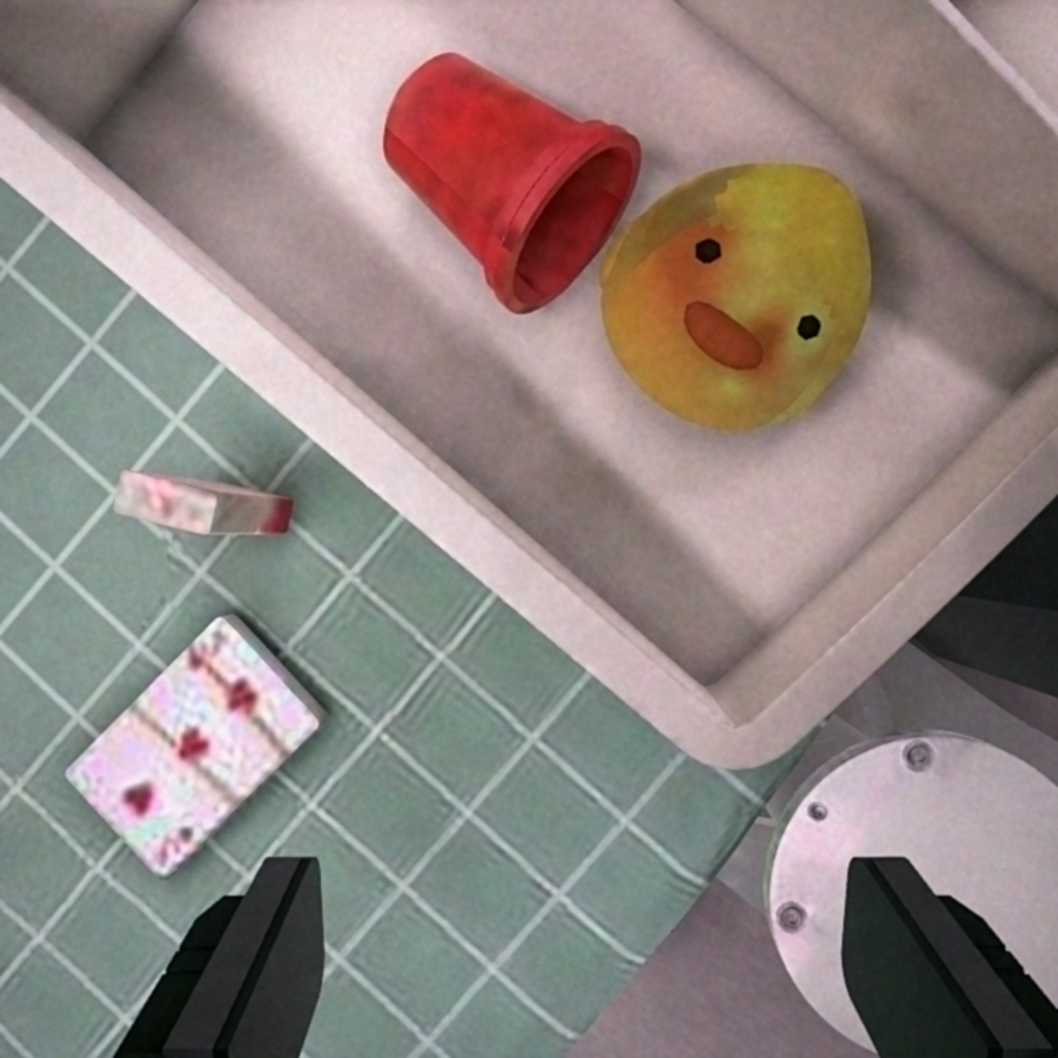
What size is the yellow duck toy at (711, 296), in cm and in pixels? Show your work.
Physical size ≈ 3.5 cm
Opposite edges: (600, 296), (869, 296)
Apparent size = 869 − 600 = 269 px
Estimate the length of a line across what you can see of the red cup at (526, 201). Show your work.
Physical size ≈ 3.8 cm
Opposite edges: (383, 137), (608, 238)
Apparent size = √((608 − 383)² + (238 − 137)²) = 247 px
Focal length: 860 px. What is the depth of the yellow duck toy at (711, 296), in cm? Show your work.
Depth = focal length × physical size ÷ apparent size = 860 × 3.5 ÷ 269 = 11.2 cm
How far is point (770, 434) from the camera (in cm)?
13.8
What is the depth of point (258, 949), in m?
0.101
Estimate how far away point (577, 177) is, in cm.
13.5
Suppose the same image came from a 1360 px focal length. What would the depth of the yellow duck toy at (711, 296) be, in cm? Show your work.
Depth = focal length × physical size ÷ apparent size = 1360 × 3.5 ÷ 269 = 17.7 cm
